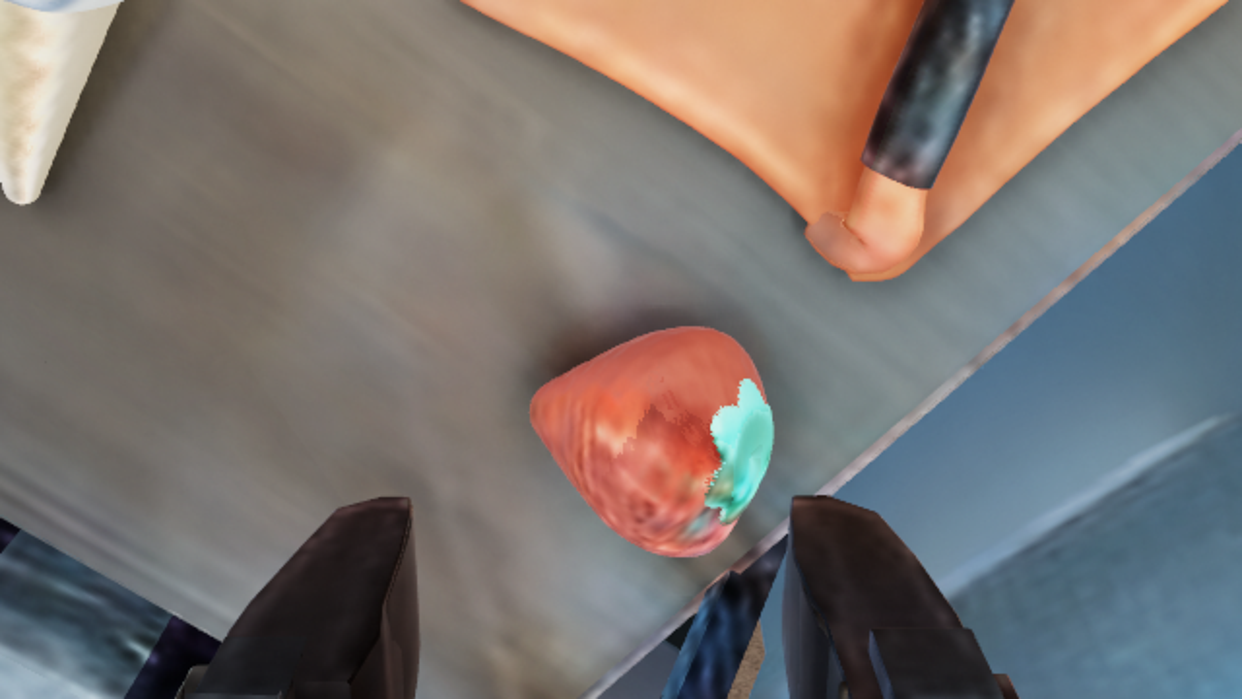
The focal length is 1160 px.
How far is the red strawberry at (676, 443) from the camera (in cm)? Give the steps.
Real span ≈ 3.8 cm
Endpoints: (612, 347), (732, 527)
Apparent span = √((732 - 612)² + (527 - 347)²) = 216 px
Distance = focal length × real span / apparent span = 1160 × 3.8 / 216 = 20.4 cm
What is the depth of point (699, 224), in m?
0.212
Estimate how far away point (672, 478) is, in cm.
19.3
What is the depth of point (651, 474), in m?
0.193
